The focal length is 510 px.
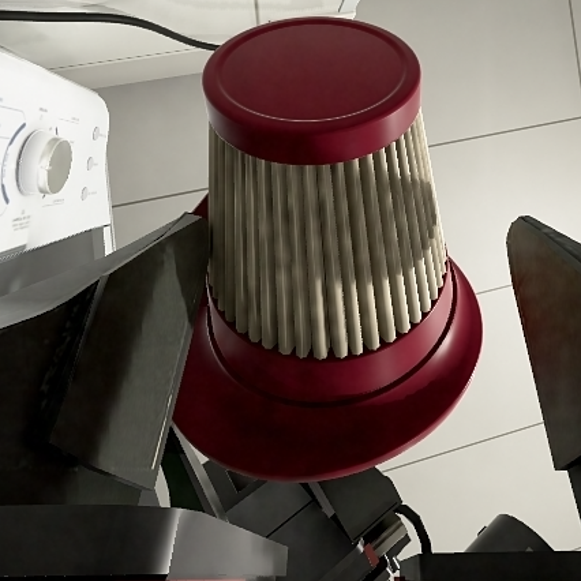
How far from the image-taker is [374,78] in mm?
108

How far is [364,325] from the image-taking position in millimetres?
141

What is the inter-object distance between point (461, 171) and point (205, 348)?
0.88m

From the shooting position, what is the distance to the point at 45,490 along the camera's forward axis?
9.3 cm

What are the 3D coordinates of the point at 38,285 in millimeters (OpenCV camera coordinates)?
(-43, -2, 101)

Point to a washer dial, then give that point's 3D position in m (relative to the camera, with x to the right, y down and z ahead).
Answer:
(38, 164), at (-0.215, -0.114, 0.478)

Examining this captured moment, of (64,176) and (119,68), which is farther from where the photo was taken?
(119,68)

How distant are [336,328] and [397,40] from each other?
75 mm

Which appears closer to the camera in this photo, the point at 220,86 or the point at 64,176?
the point at 220,86

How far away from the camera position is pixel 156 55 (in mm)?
737

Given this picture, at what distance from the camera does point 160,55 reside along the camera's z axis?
2.427 ft

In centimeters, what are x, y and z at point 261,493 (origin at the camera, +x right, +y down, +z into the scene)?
(-1.1, 9.6, 27.7)

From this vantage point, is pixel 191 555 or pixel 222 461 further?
pixel 222 461

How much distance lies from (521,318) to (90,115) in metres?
0.60

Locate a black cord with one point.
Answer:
(139, 22)

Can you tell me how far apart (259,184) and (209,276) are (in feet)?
0.18

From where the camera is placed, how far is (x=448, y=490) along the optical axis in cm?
110.5

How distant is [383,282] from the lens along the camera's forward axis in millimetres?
132

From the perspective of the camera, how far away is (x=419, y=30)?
88.6cm
